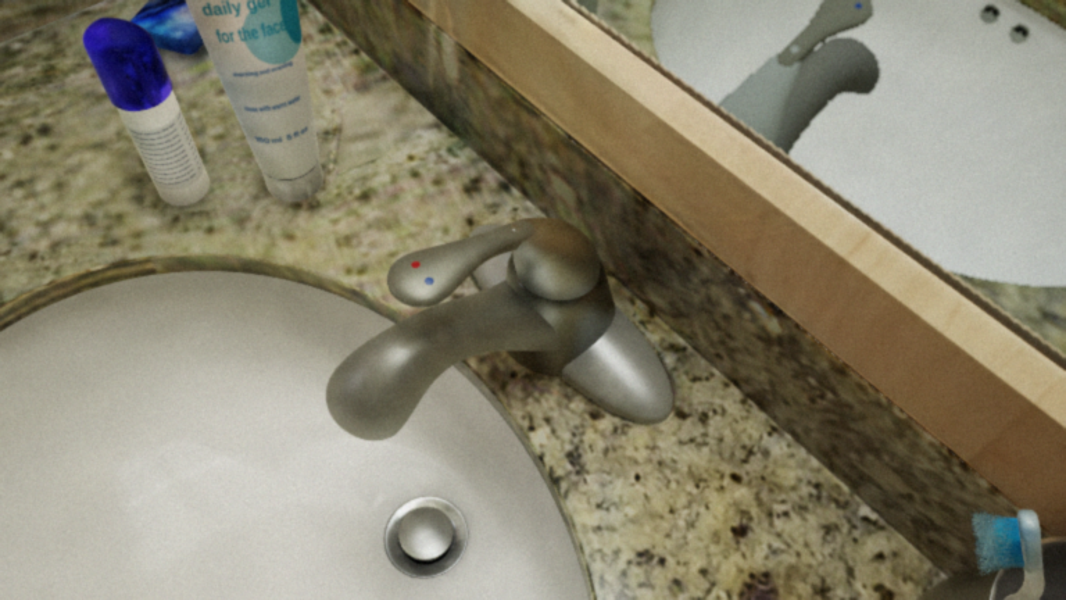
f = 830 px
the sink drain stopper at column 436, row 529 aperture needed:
37 millimeters
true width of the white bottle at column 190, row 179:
30 millimeters
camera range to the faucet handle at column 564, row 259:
393 millimeters
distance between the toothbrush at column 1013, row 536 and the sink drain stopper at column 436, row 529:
392 millimeters
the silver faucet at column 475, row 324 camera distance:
394 millimeters
